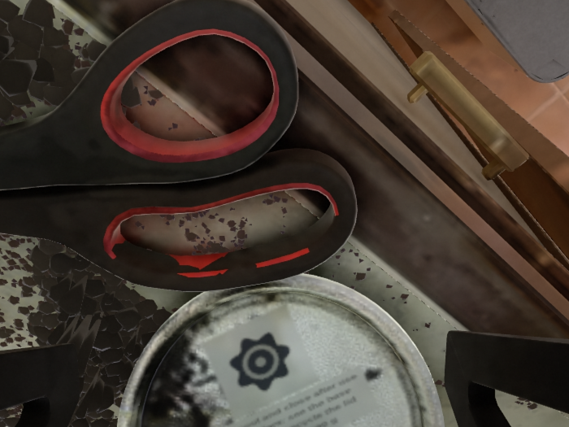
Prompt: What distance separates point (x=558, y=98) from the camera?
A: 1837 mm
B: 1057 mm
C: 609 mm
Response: B

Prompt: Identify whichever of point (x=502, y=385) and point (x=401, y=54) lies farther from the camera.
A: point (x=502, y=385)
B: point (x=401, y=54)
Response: B

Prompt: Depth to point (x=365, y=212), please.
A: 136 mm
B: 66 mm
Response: A

